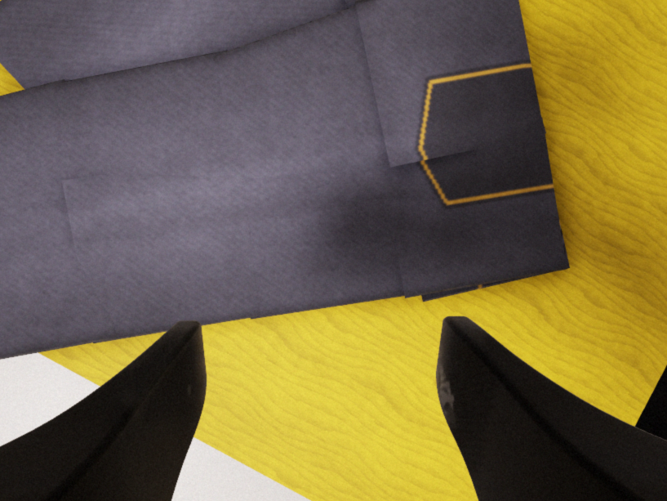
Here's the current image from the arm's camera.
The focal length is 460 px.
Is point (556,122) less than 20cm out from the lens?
No.

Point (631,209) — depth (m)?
0.250m.

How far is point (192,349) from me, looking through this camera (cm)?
10.5cm.

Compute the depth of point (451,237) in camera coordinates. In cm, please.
23.1cm.

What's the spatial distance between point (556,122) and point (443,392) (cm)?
18.9cm.

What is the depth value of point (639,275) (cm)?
25.0cm.

